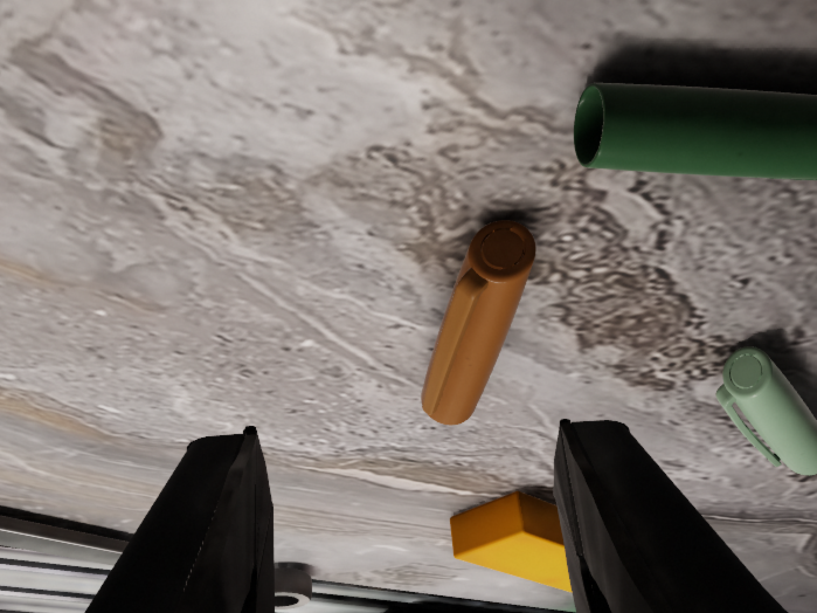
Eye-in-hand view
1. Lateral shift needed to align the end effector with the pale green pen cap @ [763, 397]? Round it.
Right by 8cm.
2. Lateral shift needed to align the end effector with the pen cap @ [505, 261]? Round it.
Right by 2cm.
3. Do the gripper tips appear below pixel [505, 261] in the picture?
Yes.
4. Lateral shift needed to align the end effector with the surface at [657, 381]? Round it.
Right by 7cm.
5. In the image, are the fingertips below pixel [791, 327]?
Yes.
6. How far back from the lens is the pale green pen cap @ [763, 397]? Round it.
Approximately 19cm.
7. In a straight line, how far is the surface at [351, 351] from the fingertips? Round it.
Approximately 9cm.
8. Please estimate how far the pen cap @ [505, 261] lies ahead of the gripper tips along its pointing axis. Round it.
Approximately 5cm.
